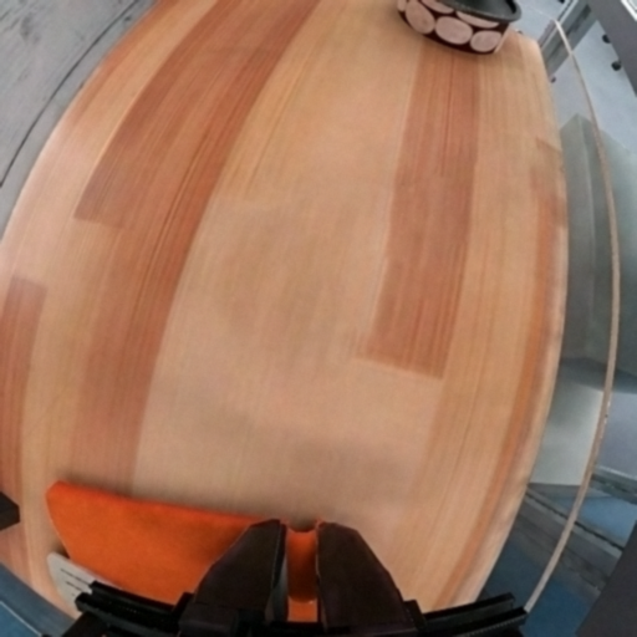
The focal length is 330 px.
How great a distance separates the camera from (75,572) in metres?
0.078

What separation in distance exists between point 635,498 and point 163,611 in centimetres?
64.5

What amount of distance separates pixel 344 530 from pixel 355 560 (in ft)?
0.056

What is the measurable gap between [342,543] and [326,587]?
0.070 ft

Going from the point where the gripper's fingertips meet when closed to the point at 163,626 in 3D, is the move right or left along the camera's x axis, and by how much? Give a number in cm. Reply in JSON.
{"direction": "left", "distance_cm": 2.6}

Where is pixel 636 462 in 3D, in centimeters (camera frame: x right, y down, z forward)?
(99.5, 45.0, 60.2)

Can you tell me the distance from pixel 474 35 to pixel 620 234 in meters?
0.337

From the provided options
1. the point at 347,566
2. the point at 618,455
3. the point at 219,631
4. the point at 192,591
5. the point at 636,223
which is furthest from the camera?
the point at 618,455

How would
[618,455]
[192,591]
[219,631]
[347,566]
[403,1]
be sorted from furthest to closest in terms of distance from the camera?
1. [618,455]
2. [403,1]
3. [192,591]
4. [347,566]
5. [219,631]

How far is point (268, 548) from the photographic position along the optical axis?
6.9 cm

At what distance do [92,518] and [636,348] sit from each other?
0.486 metres

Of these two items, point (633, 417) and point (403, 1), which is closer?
point (403, 1)

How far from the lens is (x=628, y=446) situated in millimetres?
609

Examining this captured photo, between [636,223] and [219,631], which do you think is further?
[636,223]

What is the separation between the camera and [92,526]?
8.0cm

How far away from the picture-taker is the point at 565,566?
13.2cm

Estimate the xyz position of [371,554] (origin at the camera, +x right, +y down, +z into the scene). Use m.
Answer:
(0.013, 0.059, 0.066)

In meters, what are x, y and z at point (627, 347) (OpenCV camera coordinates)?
(0.353, 0.033, 0.254)

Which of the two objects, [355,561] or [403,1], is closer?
[355,561]

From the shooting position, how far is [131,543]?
0.267 ft

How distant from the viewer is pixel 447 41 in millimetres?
115

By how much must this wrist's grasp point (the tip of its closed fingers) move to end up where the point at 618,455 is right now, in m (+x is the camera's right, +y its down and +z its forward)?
(0.882, 0.329, 0.520)

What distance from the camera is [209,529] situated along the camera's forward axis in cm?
8.4

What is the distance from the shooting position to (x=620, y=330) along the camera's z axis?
256 mm

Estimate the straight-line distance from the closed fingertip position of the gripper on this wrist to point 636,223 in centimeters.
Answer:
50.7

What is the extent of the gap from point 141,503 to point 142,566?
0.093 feet

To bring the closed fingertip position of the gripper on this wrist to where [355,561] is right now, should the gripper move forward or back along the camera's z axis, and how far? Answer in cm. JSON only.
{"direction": "back", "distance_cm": 2.2}
